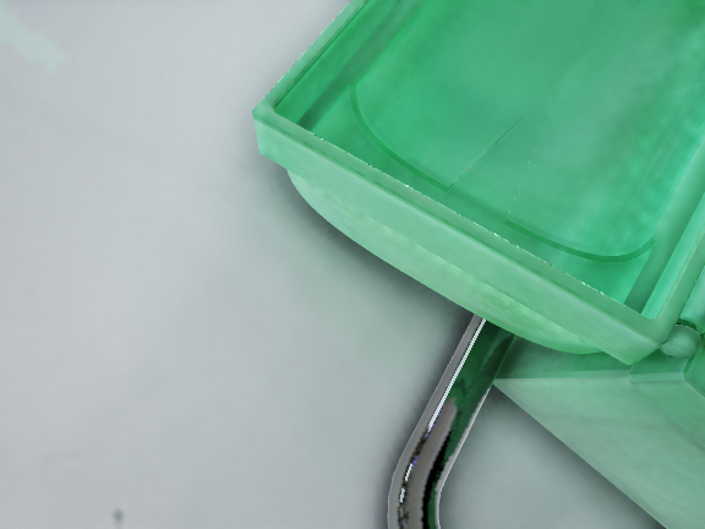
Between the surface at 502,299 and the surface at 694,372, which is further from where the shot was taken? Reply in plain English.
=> Between the surface at 694,372 and the surface at 502,299, the more distant from the lens is the surface at 502,299.
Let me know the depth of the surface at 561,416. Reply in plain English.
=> Looking through the camera, the surface at 561,416 is about 5.7 inches away.
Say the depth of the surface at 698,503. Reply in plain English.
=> The surface at 698,503 is at a depth of 5.4 inches.
